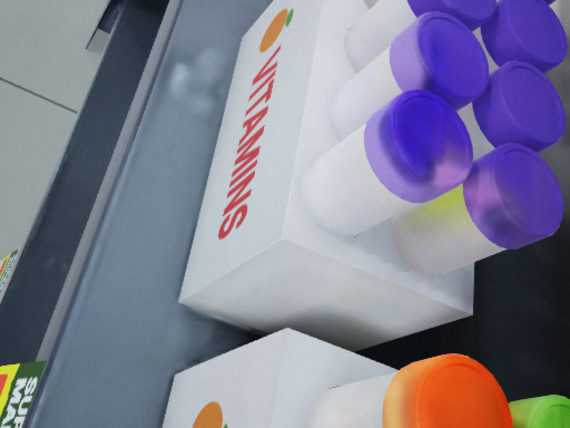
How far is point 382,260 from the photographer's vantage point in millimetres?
248

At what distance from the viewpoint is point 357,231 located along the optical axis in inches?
9.33

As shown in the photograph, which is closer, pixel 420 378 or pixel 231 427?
pixel 420 378

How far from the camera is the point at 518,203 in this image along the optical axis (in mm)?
217

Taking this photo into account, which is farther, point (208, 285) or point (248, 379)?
point (208, 285)

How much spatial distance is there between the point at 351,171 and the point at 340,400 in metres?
0.069

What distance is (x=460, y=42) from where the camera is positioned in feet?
0.757

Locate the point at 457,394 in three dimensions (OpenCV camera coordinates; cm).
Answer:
(4.3, 4.5, 17.3)

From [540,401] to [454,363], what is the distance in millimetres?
32

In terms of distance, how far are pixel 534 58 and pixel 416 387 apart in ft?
0.462

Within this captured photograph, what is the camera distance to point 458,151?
21.1 centimetres

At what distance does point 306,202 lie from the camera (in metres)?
0.237

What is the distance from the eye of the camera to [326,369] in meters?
0.216

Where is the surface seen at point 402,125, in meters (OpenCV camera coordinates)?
(0.034, -0.026, 0.202)

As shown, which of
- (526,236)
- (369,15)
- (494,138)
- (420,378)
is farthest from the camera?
(369,15)

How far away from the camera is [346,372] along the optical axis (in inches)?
8.66

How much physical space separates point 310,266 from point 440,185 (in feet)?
0.209
